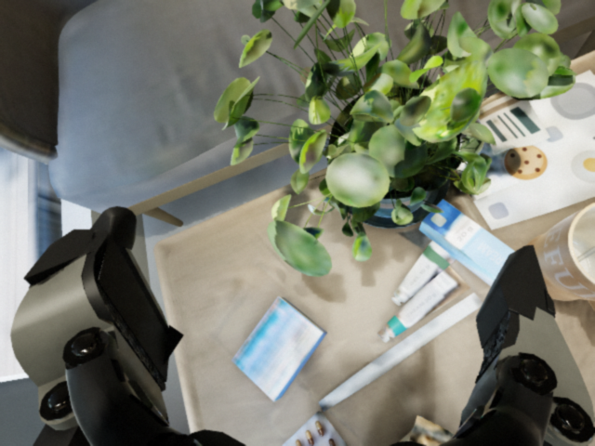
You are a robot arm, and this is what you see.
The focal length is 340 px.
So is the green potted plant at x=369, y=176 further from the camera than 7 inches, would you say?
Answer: yes
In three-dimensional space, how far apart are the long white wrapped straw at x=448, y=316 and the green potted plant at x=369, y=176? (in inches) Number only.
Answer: 10.4
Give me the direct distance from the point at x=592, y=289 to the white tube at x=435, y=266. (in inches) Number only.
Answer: 6.3
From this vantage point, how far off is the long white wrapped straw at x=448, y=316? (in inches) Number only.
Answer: 16.4
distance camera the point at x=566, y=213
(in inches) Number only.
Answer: 16.5
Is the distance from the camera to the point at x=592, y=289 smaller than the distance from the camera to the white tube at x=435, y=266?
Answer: yes
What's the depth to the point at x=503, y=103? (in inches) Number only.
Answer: 18.5
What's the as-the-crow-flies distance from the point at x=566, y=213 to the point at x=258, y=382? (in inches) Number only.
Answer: 17.3
